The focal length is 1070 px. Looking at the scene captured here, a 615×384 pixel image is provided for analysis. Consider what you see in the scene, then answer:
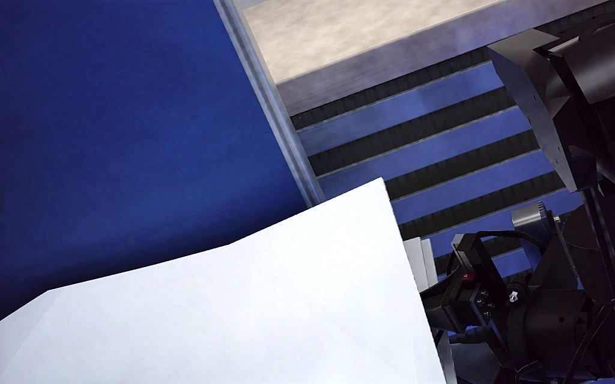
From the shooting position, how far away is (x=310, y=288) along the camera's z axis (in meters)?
0.770

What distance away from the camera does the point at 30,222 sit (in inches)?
32.87

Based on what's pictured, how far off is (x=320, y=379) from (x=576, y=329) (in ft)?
0.556

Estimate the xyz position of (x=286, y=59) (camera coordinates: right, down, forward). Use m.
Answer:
(-0.016, -0.106, 0.846)

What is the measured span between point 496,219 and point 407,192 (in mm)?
81

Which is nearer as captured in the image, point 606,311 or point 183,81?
point 606,311

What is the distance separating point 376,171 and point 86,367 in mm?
282

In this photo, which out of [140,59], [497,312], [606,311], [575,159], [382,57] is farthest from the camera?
[382,57]

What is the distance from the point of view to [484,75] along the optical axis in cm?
83.8

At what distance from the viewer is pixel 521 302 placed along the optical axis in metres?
0.684

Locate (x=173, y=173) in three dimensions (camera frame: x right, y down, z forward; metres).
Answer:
(-0.104, -0.014, 0.822)

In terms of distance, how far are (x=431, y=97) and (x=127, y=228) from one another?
263 millimetres

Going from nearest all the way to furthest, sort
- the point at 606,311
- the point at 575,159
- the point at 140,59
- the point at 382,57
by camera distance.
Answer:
1. the point at 575,159
2. the point at 606,311
3. the point at 140,59
4. the point at 382,57

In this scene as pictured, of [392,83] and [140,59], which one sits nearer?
[140,59]

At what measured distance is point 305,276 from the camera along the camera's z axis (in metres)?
0.779

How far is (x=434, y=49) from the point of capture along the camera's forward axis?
82.0cm

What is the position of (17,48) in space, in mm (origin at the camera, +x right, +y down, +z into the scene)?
(-204, -101, 749)

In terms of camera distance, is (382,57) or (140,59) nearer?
(140,59)

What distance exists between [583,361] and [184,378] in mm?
272

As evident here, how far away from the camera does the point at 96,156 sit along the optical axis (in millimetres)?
806

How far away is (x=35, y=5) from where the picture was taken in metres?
0.731

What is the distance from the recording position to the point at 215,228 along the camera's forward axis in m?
0.856

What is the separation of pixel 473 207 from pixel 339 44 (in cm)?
20.5
